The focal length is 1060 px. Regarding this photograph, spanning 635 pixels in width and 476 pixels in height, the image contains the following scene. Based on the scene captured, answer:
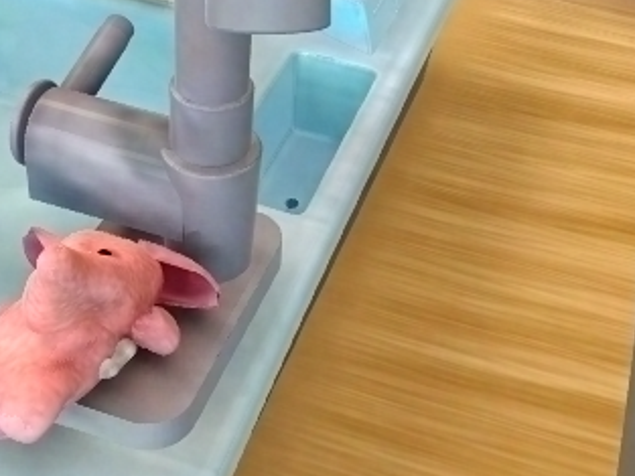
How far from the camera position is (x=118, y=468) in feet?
0.861

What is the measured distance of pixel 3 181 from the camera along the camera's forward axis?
42.6cm

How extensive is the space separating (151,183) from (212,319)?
0.133ft

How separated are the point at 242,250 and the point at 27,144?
0.065 m

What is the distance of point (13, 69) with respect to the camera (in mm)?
461

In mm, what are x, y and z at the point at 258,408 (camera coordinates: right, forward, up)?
(-16, 290, -46)

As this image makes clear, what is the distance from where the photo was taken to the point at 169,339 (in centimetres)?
26.3

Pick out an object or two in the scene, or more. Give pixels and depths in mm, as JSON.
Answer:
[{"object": "pink toy", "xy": [96, 312], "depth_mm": 256}, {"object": "gray faucet knob", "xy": [104, 53], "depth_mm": 303}]

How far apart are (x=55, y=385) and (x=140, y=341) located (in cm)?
2.9

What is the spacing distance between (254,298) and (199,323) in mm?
20

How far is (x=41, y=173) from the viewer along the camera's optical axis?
290mm

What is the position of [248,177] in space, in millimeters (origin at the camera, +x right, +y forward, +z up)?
(-18, 278, 16)

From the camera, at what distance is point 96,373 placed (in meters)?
0.254

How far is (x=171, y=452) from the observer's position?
267 millimetres

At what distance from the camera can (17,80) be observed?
18.23 inches
